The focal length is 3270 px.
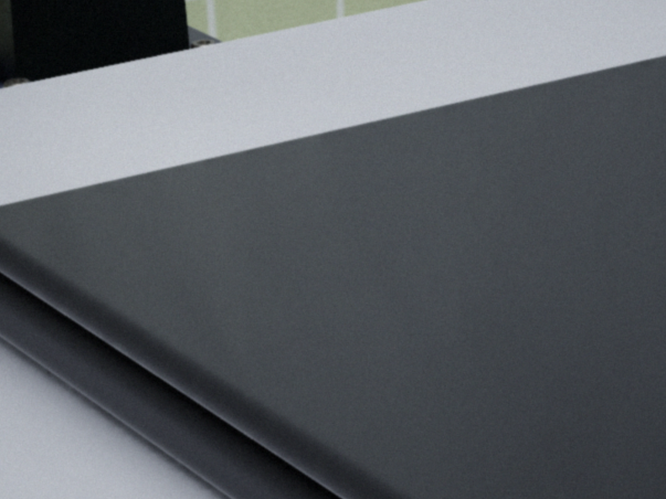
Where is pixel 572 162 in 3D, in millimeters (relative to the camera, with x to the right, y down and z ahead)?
(41, -15, 564)

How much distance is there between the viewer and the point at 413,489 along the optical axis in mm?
437

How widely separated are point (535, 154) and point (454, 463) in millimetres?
134

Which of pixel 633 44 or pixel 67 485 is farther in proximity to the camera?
pixel 633 44

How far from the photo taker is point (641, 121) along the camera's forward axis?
0.58 meters

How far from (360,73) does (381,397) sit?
0.23m

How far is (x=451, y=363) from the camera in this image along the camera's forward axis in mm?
479

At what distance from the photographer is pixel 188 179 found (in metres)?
0.57

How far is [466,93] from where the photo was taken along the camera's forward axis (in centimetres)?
67.1

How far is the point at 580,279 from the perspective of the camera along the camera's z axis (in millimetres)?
509

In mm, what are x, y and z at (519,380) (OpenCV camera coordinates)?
(27, 19, 471)

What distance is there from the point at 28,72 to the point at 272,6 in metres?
0.19

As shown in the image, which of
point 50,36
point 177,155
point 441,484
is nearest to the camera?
point 441,484

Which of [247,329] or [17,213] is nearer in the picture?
[247,329]

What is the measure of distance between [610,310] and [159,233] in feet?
0.28

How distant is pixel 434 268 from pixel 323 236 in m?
0.03

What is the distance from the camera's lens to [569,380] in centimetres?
47.0

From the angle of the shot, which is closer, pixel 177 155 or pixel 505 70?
pixel 177 155

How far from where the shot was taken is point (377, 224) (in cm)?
53.9

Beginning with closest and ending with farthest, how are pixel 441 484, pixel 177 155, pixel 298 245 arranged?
pixel 441 484 → pixel 298 245 → pixel 177 155

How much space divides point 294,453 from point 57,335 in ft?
0.26

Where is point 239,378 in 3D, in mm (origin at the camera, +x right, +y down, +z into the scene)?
(-14, 19, 479)

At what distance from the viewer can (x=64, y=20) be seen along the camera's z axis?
2.879ft
